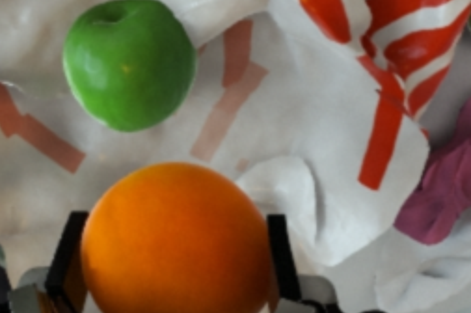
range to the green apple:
170 millimeters
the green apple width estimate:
68 millimeters
